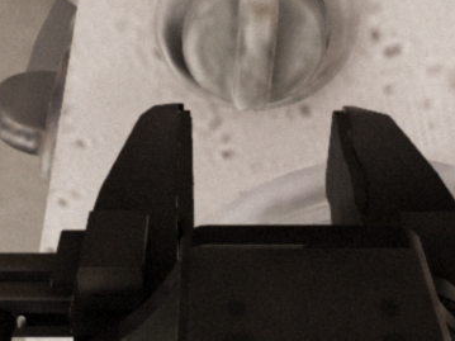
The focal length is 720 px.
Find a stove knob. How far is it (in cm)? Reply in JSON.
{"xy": [256, 27], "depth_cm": 16.7}
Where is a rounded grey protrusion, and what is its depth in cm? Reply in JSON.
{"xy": [29, 126], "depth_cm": 25.6}
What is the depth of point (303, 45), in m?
0.179
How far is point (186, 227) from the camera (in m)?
0.124
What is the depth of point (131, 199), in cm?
12.4
